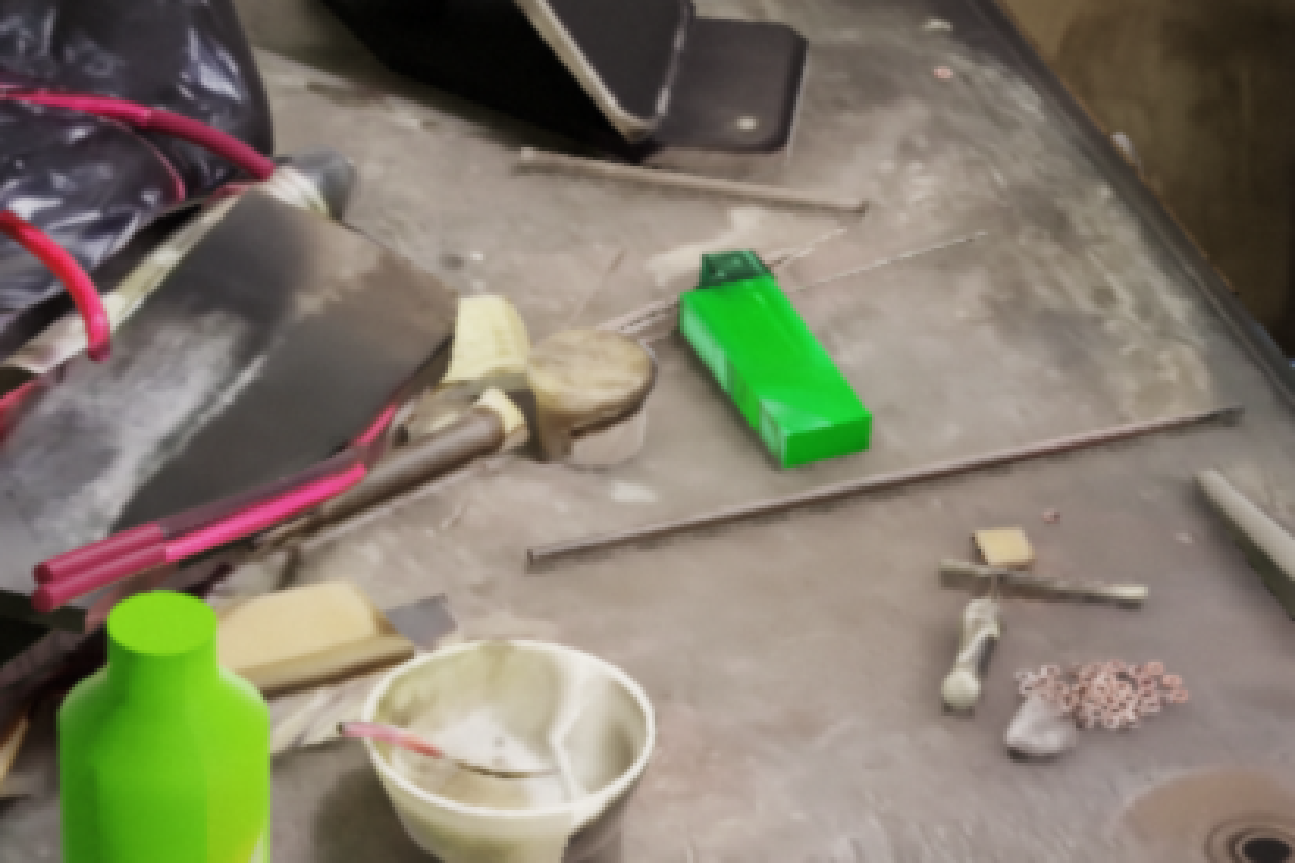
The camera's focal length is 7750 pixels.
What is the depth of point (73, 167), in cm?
194.7
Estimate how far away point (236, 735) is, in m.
1.670
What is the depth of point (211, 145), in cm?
195.7
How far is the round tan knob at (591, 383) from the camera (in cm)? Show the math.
Actual size ≈ 3.4 cm
Edges: (591, 329), (591, 466)
Size in the image = 466 − 329 = 137 px
Depth = focal length × actual size / size in the image = 7750 × 3.4 / 137 = 192.3 cm
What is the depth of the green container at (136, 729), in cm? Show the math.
Actual size ≈ 4.5 cm
Edges: (59, 728), (269, 728)
Size in the image = 269 − 59 = 210 px
Depth = focal length × actual size / size in the image = 7750 × 4.5 / 210 = 166.1 cm
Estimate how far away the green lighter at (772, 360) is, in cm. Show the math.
Actual size ≈ 2.7 cm
Edges: (727, 394), (811, 332)
Size in the image = √((811 − 727)² + (394 − 332)²) = 104 px
Depth = focal length × actual size / size in the image = 7750 × 2.7 / 104 = 201.2 cm
